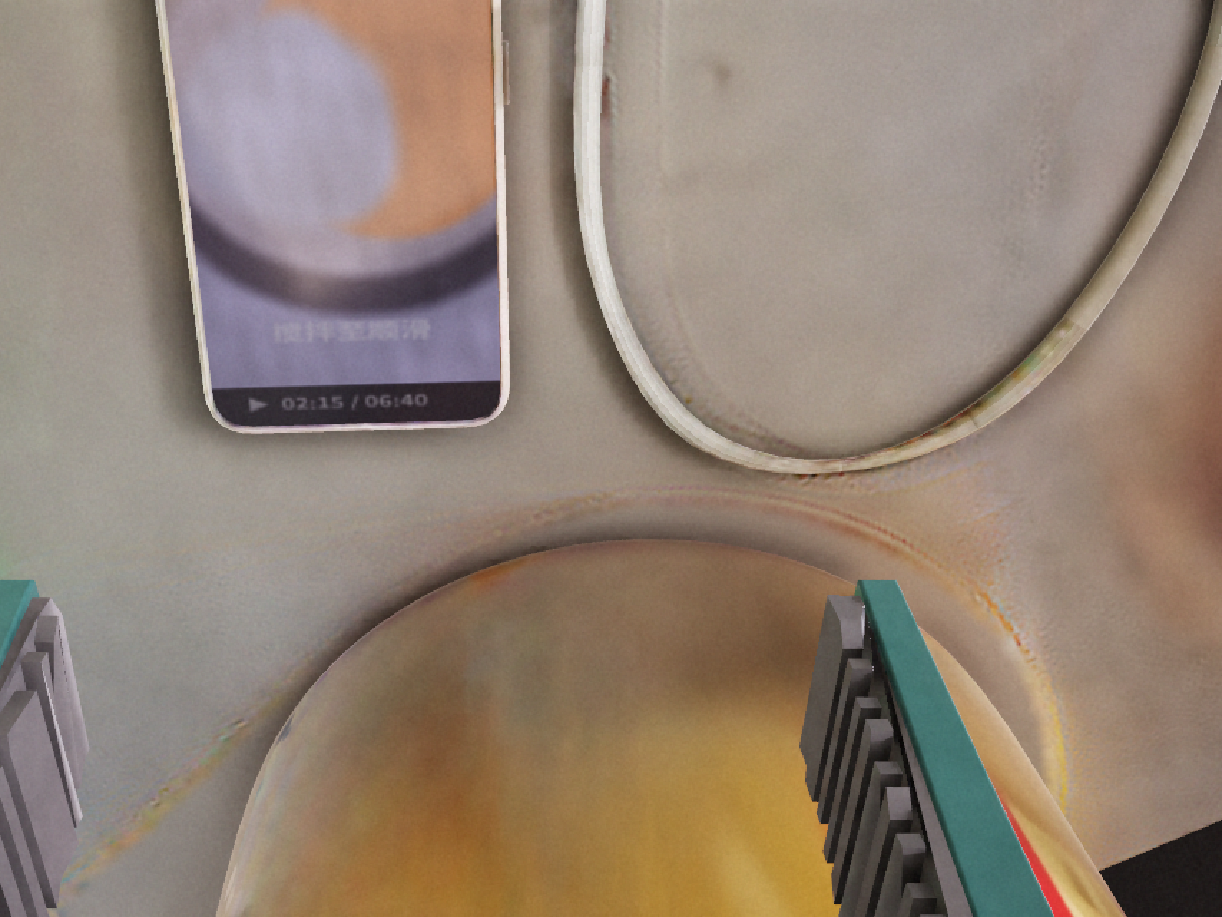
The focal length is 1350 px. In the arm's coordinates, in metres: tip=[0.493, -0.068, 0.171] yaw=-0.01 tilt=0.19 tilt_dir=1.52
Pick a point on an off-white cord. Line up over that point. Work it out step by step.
Off-white cord: at (1090, 305)
Going straight down, the gripper lands at: (464, 222)
Offset right in the picture ≈ 0.155 m
Offset up in the picture ≈ -0.022 m
Picture right, in the arm's axes = (cos(yaw), sin(yaw)) = (cos(-0.01), sin(-0.01)) = (1.000, -0.010)
Picture up, in the arm's axes = (-sin(yaw), cos(yaw)) = (0.010, 1.000)
Move = offset right * picture right + offset up * picture up = 0.155 * (1.000, -0.010) + (-0.022) * (0.010, 1.000) = (0.155, -0.024) m
Goal = tip + move = (0.493, -0.068) + (0.155, -0.024) = (0.648, -0.092) m
Distance to move = sqrt(0.155^2 + (-0.024)^2) = 0.157 m
Lined up before the move (within 0.02 m)? 0.157 >= 0.02, so no
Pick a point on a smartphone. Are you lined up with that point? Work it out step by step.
Smartphone: at (302, 166)
Going straight down, the gripper lands at: (464, 222)
Offset right in the picture ≈ -0.037 m
Offset up in the picture ≈ 0.014 m
Picture right, in the arm's axes = (cos(yaw), sin(yaw)) = (cos(-0.01), sin(-0.01)) = (1.000, -0.010)
Picture up, in the arm's axes = (-sin(yaw), cos(yaw)) = (0.010, 1.000)
Move = offset right * picture right + offset up * picture up = -0.037 * (1.000, -0.010) + 0.014 * (0.010, 1.000) = (-0.037, 0.014) m
Goal = tip + move = (0.493, -0.068) + (-0.037, 0.014) = (0.456, -0.054) m
Distance to move = sqrt((-0.037)^2 + 0.014^2) = 0.040 m
Lined up (within 0.02 m)? 0.040 >= 0.02, so no
